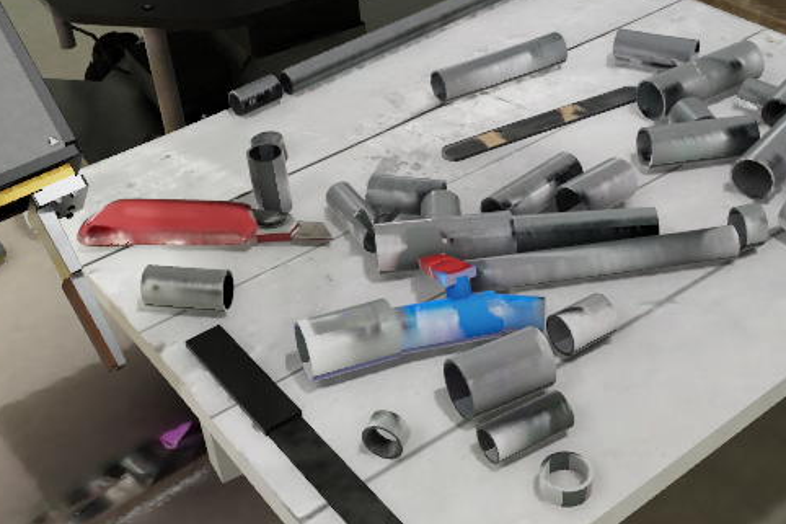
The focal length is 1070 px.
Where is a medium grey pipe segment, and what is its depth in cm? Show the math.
Pixel: (555, 51)
Edges: (432, 89), (565, 45)
Size in the image = √((565 − 432)² + (89 − 45)²) = 140 px
True size ≈ 11.7 cm
Distance = focal length × true size ÷ size in the image = 1070 × 11.7 ÷ 140 = 89.4 cm
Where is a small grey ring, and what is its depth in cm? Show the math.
Pixel: (387, 448)
Edges: (367, 424), (405, 444)
Size in the image = √((405 − 367)² + (444 − 424)²) = 43 px
True size ≈ 2.3 cm
Distance = focal length × true size ÷ size in the image = 1070 × 2.3 ÷ 43 = 57.2 cm
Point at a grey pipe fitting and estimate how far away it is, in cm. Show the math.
Pixel: (734, 67)
Edges: (637, 105), (761, 53)
Size in the image = √((761 − 637)² + (105 − 53)²) = 134 px
True size ≈ 10.6 cm
Distance = focal length × true size ÷ size in the image = 1070 × 10.6 ÷ 134 = 84.6 cm
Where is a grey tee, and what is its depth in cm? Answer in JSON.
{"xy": [457, 237], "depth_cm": 67.0}
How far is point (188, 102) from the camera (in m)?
1.182
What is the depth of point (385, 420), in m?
0.558
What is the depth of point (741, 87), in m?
0.811
